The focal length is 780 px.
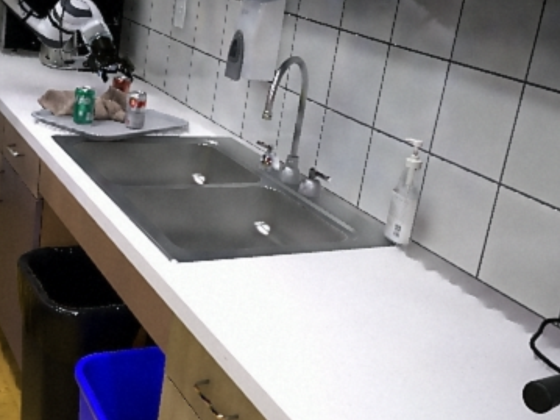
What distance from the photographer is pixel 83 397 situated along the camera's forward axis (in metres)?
1.74

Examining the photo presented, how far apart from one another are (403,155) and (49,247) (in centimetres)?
106.9

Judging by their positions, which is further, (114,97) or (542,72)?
(114,97)

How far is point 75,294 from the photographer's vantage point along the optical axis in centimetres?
230.4

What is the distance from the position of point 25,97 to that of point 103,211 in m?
1.01

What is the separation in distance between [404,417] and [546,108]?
0.66 metres

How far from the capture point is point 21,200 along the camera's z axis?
2319 mm

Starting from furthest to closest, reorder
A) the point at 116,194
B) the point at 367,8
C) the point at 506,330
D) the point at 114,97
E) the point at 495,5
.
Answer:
the point at 114,97 > the point at 367,8 > the point at 116,194 > the point at 495,5 > the point at 506,330

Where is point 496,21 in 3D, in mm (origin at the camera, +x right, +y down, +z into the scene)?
(422, -368, 1520)

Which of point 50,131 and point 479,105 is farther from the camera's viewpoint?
point 50,131

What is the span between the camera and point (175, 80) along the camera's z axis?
9.097 ft

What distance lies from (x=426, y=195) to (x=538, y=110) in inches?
13.38

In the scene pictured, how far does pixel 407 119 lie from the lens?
1746mm

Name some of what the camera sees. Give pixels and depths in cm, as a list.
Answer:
- faucet spout (298, 61): 184.6 cm

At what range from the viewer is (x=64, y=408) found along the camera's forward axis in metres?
2.03

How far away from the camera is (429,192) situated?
1.70m

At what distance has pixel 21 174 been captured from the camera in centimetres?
231.7

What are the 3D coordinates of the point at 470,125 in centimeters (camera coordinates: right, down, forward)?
(38.5, -17.1, 159.1)
